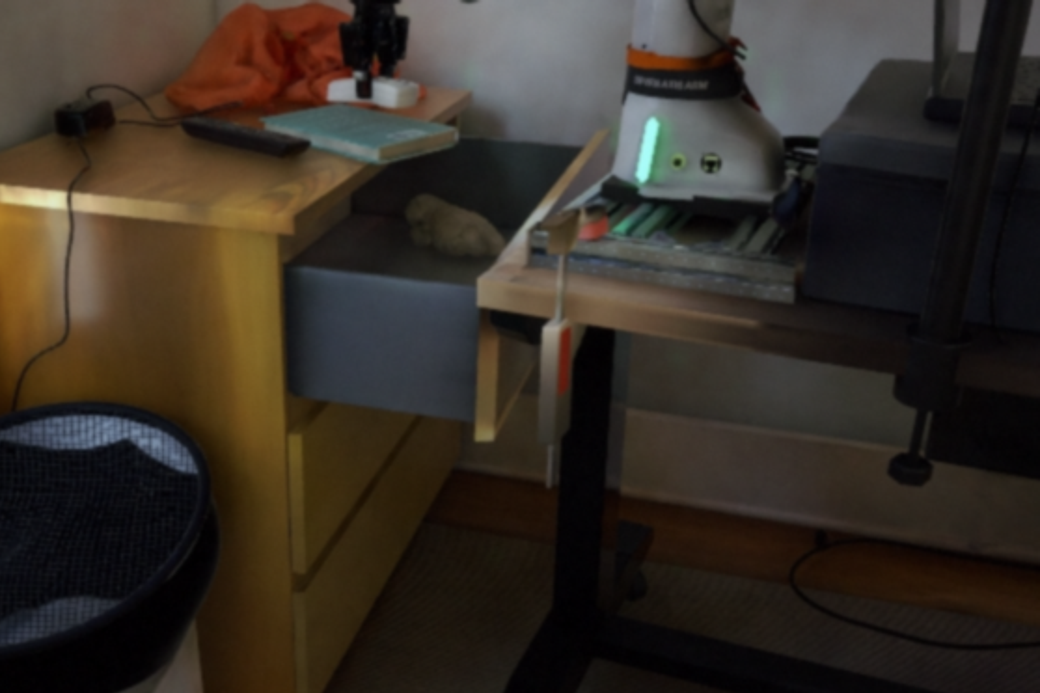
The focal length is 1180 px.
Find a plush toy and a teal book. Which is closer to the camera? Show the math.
Plush toy: pixel (453, 237), depth ≈ 189.7 cm
Teal book: pixel (315, 127), depth ≈ 162.9 cm
Compare the depths: 162.9 < 189.7
Answer: teal book
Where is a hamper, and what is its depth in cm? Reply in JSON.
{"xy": [92, 690], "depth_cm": 126.0}
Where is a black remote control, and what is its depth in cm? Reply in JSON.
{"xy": [282, 142], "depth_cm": 153.7}
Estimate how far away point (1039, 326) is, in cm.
108.0
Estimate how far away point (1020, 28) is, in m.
0.955
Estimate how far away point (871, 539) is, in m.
2.138
